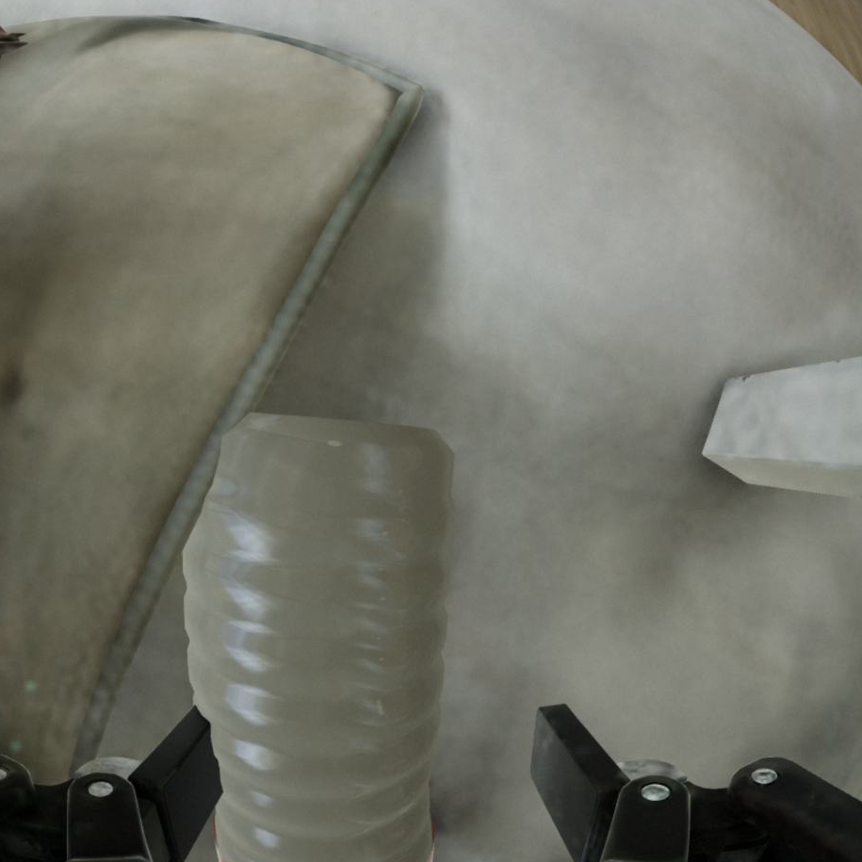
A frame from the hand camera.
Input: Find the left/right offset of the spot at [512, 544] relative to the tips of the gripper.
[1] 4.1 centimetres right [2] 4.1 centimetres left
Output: 1
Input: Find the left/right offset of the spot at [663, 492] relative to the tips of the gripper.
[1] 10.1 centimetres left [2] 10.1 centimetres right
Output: 2
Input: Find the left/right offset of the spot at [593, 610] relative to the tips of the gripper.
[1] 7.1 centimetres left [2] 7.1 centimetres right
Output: 2
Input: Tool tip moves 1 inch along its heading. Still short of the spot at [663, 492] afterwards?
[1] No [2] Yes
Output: 2
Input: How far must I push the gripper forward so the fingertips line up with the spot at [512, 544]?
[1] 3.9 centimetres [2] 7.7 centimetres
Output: 1
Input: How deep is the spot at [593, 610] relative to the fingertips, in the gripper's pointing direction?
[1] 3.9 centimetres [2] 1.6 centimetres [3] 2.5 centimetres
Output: 1
